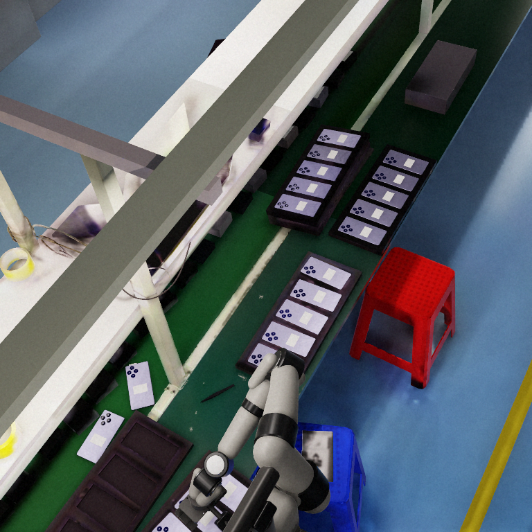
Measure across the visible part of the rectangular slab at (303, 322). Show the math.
Real span ≈ 21.3 cm
Endpoints: (274, 304), (326, 337)
Apparent span = sqrt((326 - 274)^2 + (337 - 304)^2) = 62 px
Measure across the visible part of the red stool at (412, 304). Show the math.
Real span ≈ 47.7 cm
Endpoints: (386, 361), (433, 261)
Apparent span = sqrt((433 - 386)^2 + (361 - 261)^2) = 110 px
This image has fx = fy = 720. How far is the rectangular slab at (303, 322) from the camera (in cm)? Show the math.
Distance from the camera = focal length * real span / apparent span = 720 * 21.3 / 62 = 247.4 cm
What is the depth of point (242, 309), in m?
2.429
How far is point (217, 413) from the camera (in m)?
2.209
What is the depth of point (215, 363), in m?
2.314
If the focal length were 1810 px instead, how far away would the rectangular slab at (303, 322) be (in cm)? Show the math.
Distance from the camera = focal length * real span / apparent span = 1810 * 21.3 / 62 = 621.8 cm
